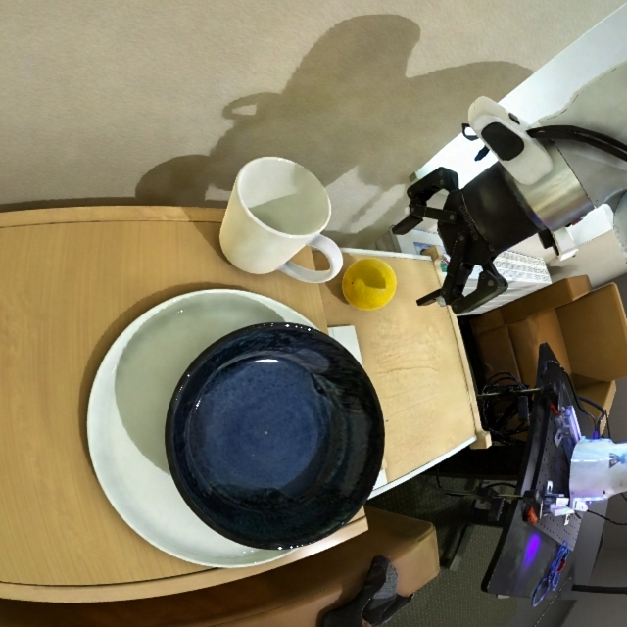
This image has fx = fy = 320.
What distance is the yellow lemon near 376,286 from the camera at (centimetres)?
38.2

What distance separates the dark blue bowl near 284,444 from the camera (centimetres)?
27.5

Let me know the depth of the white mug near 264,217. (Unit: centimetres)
34.8

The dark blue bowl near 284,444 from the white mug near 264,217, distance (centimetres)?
24.5

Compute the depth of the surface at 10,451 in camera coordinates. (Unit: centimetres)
16.4

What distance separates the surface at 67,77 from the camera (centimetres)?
18.1

